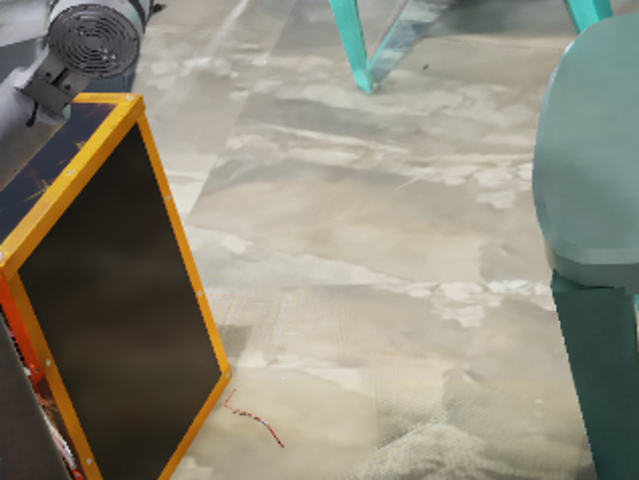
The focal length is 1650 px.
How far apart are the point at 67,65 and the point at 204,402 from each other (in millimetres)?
748

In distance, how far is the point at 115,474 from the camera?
1.807 metres

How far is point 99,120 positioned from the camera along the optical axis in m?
1.785

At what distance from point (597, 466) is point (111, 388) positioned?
1.816 ft

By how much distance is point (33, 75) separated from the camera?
1.324 meters

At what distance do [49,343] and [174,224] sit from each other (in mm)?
273

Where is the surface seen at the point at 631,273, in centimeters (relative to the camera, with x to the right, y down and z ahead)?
(25.6, 2.7, 137.3)

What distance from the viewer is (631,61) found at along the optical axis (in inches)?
63.15

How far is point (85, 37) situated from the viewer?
1.293 m

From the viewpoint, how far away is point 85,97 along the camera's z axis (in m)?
1.832

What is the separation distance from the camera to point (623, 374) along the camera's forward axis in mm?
1441

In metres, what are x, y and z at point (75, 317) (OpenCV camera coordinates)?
(-0.255, 0.081, 1.718)

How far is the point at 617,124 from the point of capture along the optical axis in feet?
5.002

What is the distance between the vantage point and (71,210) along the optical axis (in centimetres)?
170.1

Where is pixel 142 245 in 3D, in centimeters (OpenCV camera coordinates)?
(-19.7, 0.6, 183.2)
